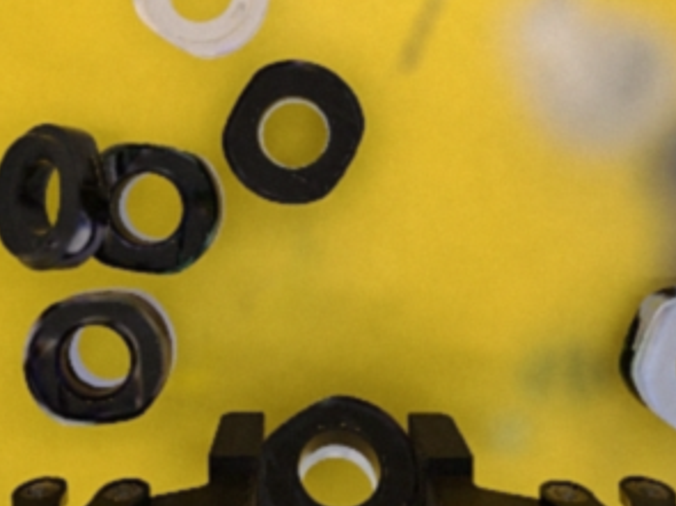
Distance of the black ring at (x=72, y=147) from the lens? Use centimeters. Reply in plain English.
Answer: The camera is 10.9cm from the black ring at (x=72, y=147).
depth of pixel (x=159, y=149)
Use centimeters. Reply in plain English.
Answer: I'd say 11.6cm.
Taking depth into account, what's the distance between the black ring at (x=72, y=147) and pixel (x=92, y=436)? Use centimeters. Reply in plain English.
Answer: It comes to 6.2cm.
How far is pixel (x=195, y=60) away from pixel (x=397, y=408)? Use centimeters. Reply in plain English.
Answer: 8.3cm
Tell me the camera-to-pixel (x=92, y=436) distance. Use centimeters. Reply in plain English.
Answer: It's roughly 13.4cm from the lens.
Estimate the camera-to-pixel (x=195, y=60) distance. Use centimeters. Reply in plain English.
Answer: 12.4cm.
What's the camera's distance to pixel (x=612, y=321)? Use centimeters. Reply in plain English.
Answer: The camera is 13.5cm from pixel (x=612, y=321).
